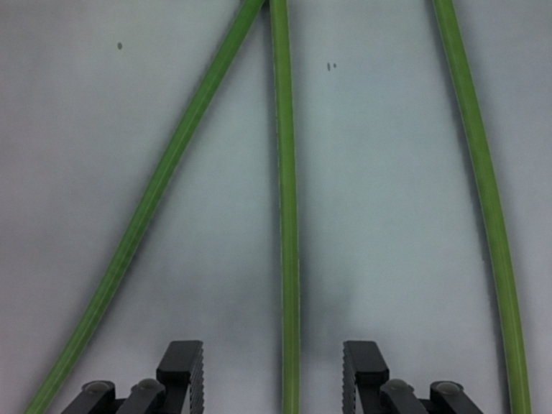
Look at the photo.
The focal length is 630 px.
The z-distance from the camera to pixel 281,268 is 183 mm.
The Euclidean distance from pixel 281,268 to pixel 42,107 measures 85 mm.
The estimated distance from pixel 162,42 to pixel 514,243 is 118 mm.
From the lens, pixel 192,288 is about 183 mm away.
